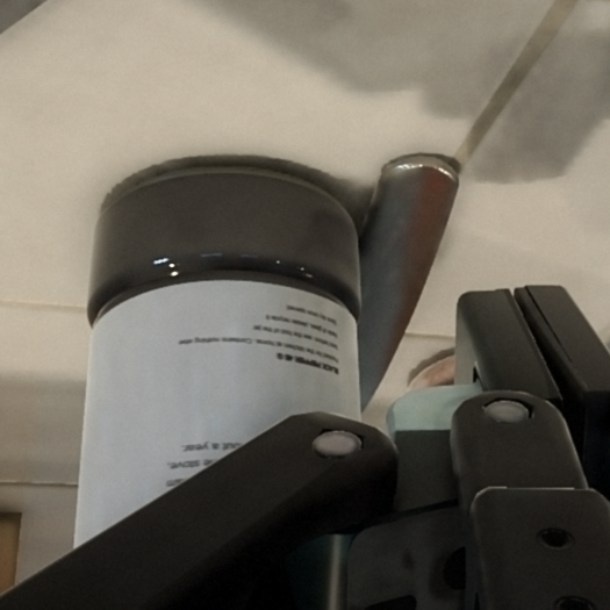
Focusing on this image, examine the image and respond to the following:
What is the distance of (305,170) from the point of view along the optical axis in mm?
189

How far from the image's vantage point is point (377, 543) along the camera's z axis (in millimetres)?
114

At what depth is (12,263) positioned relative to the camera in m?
0.215

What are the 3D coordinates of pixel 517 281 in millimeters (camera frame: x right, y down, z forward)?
(42, -5, 228)

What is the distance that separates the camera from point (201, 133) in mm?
179

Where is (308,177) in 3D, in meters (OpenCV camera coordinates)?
(0.001, -0.021, 0.191)

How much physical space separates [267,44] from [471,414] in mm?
65

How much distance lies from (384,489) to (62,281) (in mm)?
122

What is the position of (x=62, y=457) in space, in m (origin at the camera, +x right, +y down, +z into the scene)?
(-0.062, 0.038, 0.311)

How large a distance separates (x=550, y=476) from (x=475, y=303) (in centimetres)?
5.1

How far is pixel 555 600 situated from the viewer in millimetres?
86

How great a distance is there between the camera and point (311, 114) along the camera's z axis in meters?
0.175

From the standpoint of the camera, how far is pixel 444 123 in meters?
0.178

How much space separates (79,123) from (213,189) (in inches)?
0.88

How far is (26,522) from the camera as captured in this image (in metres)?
0.362

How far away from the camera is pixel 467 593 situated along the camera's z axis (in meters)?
0.105
